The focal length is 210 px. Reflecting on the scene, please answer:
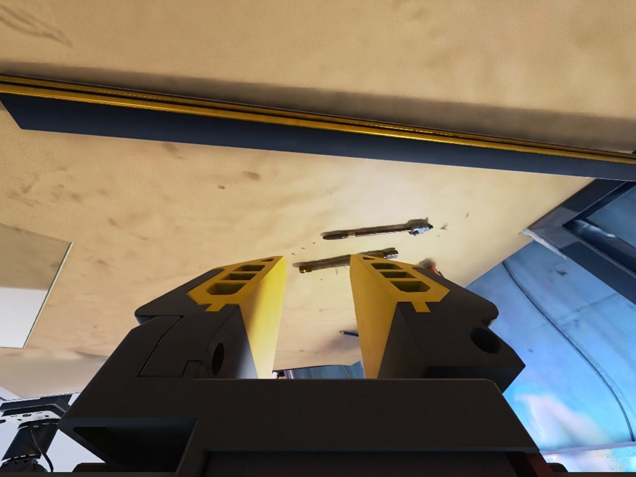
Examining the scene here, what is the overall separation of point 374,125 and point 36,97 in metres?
0.210

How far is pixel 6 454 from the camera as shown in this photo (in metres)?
0.429

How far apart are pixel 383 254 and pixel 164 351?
29.8 cm

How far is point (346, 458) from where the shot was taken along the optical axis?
28mm

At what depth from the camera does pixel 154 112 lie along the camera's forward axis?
0.436ft

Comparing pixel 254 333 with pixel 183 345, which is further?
pixel 254 333

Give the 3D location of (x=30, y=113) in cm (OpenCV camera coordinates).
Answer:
(-16.9, -7.3, 12.4)

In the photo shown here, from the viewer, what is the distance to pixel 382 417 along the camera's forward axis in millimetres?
31

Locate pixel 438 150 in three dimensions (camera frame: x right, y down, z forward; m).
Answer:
(0.104, -0.076, 0.183)

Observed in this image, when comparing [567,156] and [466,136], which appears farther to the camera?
[567,156]

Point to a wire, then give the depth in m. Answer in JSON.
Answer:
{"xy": [618, 402], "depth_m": 0.295}

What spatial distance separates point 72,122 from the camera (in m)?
0.130

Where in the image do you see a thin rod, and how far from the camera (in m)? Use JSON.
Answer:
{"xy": [343, 263], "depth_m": 0.297}

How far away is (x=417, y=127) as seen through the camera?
0.174m

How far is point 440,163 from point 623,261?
1.078ft

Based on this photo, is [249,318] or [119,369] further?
[249,318]

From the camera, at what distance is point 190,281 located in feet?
0.239

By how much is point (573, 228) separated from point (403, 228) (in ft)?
0.901

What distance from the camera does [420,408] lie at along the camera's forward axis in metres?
0.032
